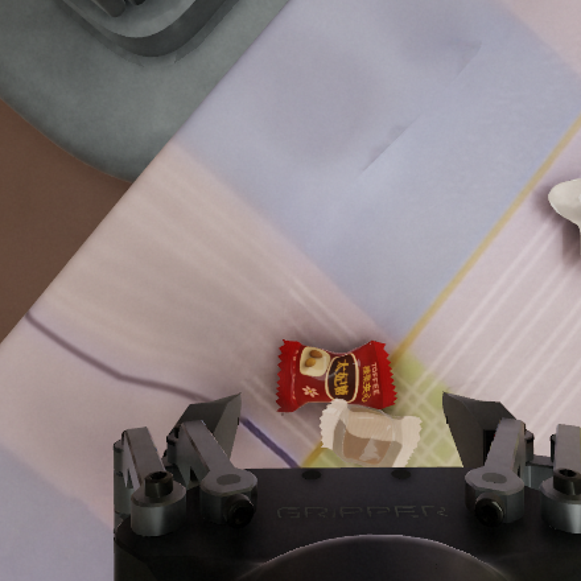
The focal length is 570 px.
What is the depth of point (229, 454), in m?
0.19
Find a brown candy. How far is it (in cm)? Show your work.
Pixel: (355, 423)
Edges: (319, 424), (415, 447)
Size in the image = sqrt((415 - 319)^2 + (447 - 424)^2) = 99 px
True size ≈ 4.4 cm
Depth = focal length * true size / size in the image = 570 * 4.4 / 99 = 25.3 cm
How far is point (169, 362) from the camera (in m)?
0.25
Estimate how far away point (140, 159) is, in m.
0.74
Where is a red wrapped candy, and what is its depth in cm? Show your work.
Pixel: (313, 369)
Edges: (278, 375), (391, 375)
Size in the image = 391 - 278 = 113 px
True size ≈ 4.8 cm
Depth = focal length * true size / size in the image = 570 * 4.8 / 113 = 24.2 cm
